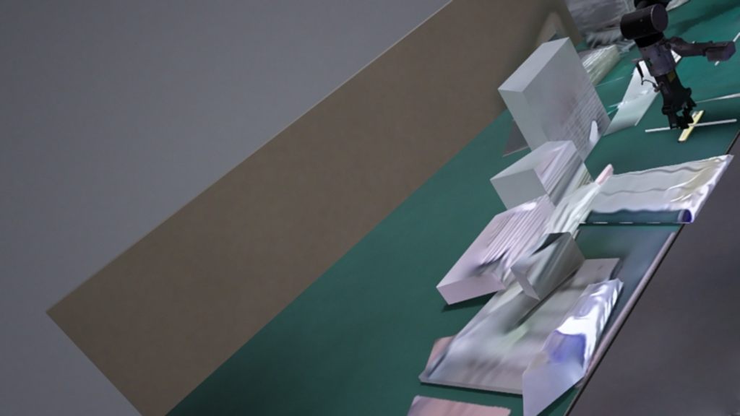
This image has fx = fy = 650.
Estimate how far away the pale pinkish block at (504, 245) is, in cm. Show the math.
Actual size ≈ 31.6 cm
Edge pixels: (459, 301), (547, 195)
Size in the image = √((547 - 459)² + (301 - 195)²) = 138 px
Depth = focal length · actual size / size in the image = 650 · 31.6 / 138 = 148.8 cm
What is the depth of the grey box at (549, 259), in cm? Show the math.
Actual size ≈ 13.6 cm
Edge pixels: (521, 286), (573, 238)
Size in the image = √((573 - 521)² + (286 - 238)²) = 71 px
Depth = focal length · actual size / size in the image = 650 · 13.6 / 71 = 124.5 cm
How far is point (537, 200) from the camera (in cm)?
147.4
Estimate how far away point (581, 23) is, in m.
2.291
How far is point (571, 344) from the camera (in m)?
1.044
